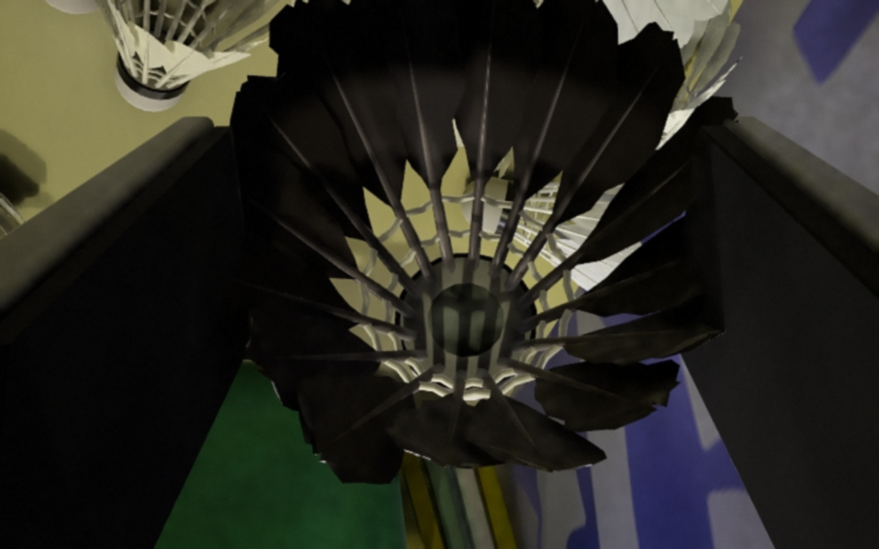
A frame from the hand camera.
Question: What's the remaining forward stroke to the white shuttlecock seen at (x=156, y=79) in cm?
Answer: 18.1 cm.

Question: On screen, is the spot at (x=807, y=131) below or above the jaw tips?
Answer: Above.

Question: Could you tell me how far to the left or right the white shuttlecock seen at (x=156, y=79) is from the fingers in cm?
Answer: Left: 10.8 cm.

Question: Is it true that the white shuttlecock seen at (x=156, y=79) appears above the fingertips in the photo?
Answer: Yes.

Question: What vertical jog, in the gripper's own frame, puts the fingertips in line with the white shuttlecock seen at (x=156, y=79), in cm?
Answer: Down: 1.9 cm.

